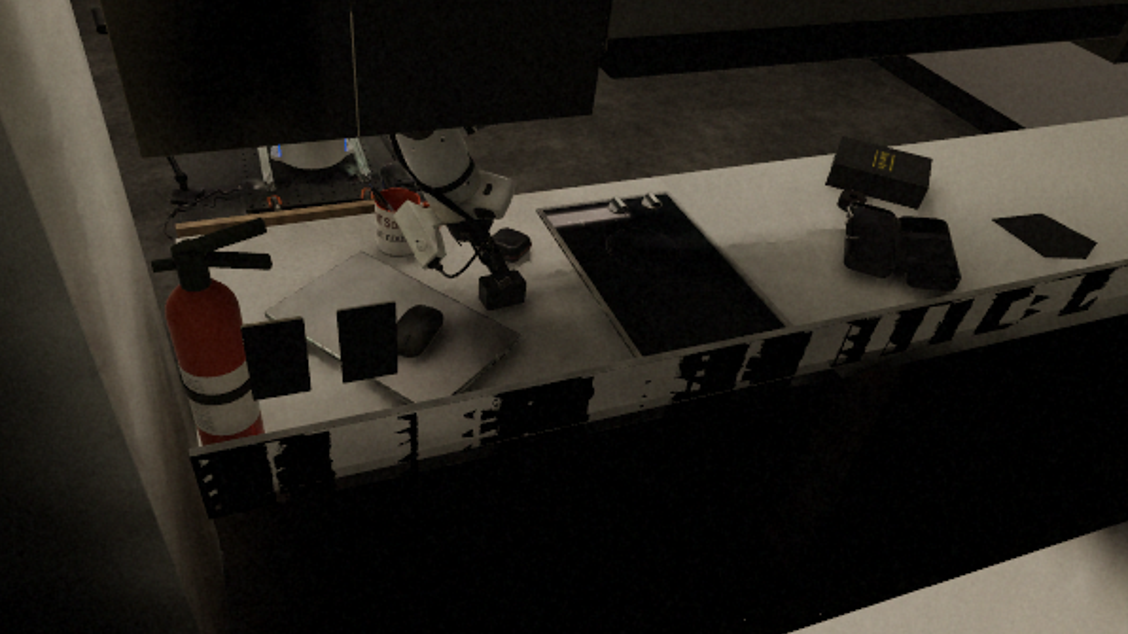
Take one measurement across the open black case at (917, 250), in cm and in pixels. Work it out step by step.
Actual size ≈ 21.1 cm
Endpoints: (846, 235), (957, 259)
Size in the image = √((957 − 846)² + (259 − 235)²) = 114 px
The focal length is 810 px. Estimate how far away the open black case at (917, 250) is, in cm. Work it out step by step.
Depth = focal length × actual size ÷ size in the image = 810 × 21.1 ÷ 114 = 149.9 cm
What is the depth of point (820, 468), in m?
1.786
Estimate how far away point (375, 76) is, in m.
0.759
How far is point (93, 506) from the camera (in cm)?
105.6
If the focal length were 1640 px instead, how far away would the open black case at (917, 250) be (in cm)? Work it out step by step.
Depth = focal length × actual size ÷ size in the image = 1640 × 21.1 ÷ 114 = 303.5 cm
